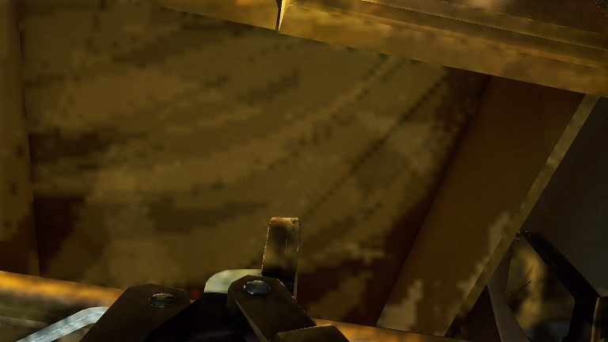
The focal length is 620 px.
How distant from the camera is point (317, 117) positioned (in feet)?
1.41

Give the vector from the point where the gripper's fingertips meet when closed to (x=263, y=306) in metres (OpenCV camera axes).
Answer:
(-0.033, 0.003, -0.059)

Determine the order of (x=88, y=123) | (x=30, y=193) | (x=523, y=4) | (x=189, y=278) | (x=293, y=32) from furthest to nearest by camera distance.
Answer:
(x=189, y=278) > (x=30, y=193) > (x=88, y=123) > (x=523, y=4) > (x=293, y=32)

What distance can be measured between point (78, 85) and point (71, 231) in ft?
0.47

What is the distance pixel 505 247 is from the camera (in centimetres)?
35.4

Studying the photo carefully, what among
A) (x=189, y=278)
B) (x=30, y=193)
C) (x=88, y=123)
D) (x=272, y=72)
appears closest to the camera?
(x=272, y=72)

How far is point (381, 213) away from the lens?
48.4 centimetres

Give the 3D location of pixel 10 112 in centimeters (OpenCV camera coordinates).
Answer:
(-19.0, -3.8, 40.1)

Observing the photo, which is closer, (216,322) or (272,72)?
(216,322)

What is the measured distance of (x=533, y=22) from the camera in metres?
0.27

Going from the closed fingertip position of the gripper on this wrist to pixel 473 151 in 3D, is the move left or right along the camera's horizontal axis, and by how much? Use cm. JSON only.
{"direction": "right", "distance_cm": 8.7}

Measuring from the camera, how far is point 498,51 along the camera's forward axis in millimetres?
257

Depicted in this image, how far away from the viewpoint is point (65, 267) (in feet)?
1.74

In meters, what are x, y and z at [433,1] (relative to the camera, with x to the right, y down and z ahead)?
(0.055, -0.072, 0.263)

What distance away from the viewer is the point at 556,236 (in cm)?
42.7

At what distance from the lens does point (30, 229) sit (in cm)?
48.7

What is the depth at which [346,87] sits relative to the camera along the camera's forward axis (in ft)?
1.35

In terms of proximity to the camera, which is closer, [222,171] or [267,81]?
[267,81]

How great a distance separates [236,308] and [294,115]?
1.048ft

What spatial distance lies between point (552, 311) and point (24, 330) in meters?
0.27

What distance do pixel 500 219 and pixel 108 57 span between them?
0.26 metres

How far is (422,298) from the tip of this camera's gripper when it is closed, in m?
0.30

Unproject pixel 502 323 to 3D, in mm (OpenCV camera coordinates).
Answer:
(155, 119, 483)

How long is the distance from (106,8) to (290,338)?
0.33m

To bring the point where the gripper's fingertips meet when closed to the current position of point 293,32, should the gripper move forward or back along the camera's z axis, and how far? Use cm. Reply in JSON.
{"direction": "forward", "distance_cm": 8.0}

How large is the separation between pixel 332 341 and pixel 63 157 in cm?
40.2

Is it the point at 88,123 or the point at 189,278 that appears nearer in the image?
the point at 88,123
